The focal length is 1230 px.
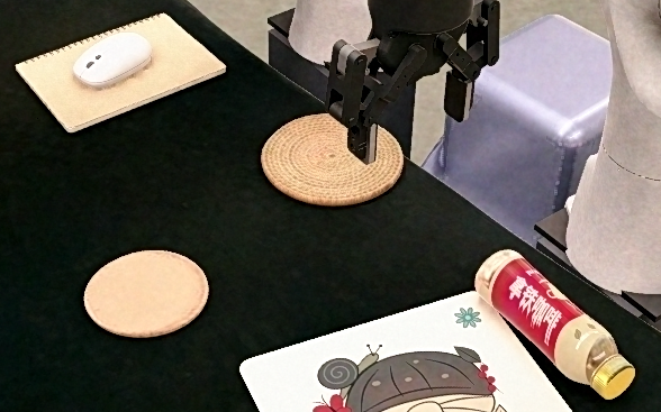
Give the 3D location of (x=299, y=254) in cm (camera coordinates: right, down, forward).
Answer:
(-3.2, 5.0, 128.1)

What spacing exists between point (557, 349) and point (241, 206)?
390 millimetres

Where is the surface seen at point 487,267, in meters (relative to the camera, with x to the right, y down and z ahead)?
(0.153, 0.060, 1.200)

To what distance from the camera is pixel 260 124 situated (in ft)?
4.754

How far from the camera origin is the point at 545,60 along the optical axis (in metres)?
1.507

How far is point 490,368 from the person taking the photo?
1.163m

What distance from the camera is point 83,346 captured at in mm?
1178

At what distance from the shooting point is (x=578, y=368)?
1124mm

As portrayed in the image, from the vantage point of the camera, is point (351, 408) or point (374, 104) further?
point (351, 408)

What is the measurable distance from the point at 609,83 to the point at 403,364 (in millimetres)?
502

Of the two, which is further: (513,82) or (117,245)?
(513,82)

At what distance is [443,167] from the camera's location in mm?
1598

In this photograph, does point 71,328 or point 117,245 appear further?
point 117,245

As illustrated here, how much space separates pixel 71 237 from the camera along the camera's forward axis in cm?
129.4

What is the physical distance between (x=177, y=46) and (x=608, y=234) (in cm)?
61.9

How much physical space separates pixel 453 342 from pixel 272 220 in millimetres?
253

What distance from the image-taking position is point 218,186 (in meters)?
1.361
